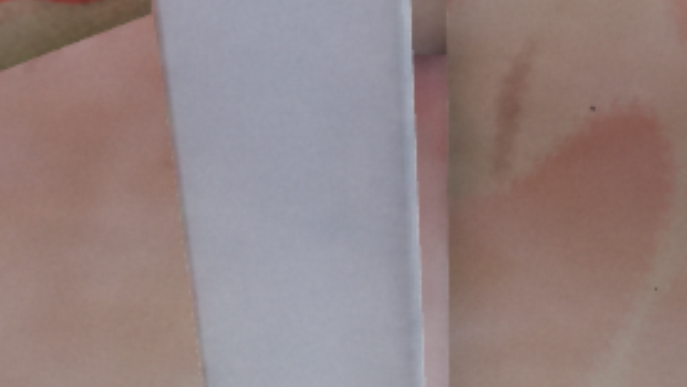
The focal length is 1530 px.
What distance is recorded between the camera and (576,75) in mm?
296

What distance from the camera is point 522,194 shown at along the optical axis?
26.3cm

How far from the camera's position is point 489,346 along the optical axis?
23.0cm

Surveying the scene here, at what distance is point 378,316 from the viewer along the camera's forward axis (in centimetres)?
8.0

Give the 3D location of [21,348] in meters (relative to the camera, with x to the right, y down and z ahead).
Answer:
(-0.048, 0.023, 0.234)

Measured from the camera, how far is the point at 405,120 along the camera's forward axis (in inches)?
2.89

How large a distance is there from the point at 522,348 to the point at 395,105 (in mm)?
160

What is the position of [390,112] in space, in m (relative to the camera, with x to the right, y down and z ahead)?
(0.002, -0.004, 0.073)

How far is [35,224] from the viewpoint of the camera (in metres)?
0.26

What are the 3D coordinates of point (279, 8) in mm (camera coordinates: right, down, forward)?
(-3, -8, 71)

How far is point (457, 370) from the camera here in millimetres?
225

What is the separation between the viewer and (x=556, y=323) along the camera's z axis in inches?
9.18

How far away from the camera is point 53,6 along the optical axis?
0.33m
